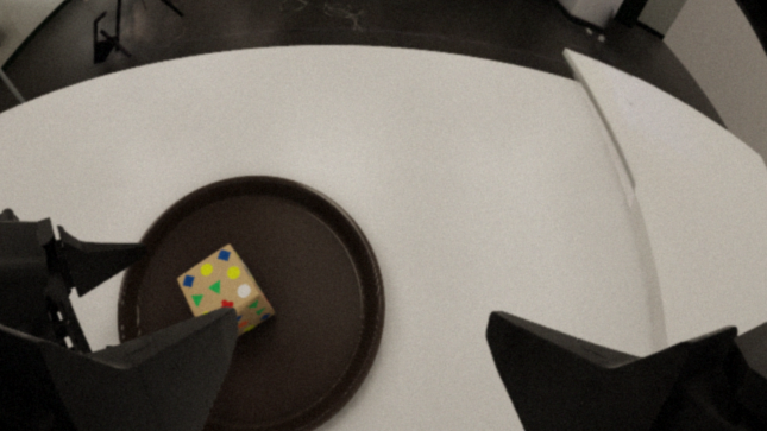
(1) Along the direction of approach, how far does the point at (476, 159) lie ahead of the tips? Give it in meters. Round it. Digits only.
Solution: 0.30
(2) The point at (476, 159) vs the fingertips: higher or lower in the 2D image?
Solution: Higher
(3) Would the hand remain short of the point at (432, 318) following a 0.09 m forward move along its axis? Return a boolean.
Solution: True
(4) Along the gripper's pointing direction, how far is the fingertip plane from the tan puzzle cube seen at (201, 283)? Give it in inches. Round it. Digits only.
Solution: 5
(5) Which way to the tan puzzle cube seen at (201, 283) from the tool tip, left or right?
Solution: left
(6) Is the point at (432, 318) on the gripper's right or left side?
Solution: right
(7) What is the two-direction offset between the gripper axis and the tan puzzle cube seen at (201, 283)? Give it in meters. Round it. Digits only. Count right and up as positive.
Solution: (-0.12, -0.04)
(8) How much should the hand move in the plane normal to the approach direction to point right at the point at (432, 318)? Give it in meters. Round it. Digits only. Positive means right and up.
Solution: (0.08, -0.09)
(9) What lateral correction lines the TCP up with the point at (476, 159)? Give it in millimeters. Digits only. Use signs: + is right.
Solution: 156
